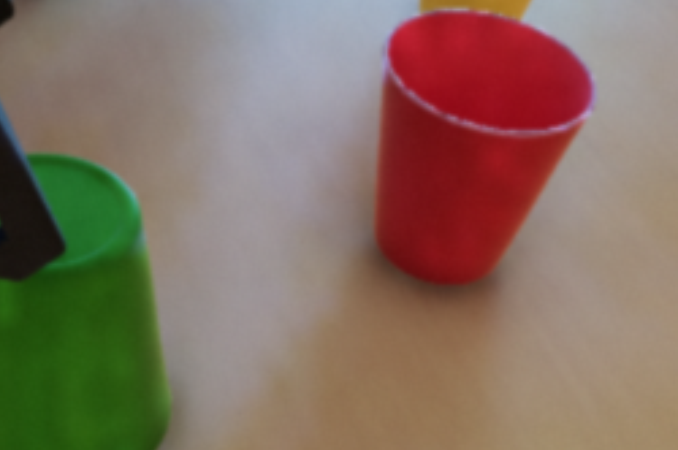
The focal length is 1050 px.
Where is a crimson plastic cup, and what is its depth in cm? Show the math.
Location: (505, 82)
Edges: (476, 281), (493, 13)
Size in the image = √((493 - 476)² + (281 - 13)²) = 269 px
Actual size ≈ 10.1 cm
Depth = focal length × actual size / size in the image = 1050 × 10.1 / 269 = 39.4 cm
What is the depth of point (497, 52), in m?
0.40
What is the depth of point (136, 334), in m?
0.30
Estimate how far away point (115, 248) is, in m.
0.28
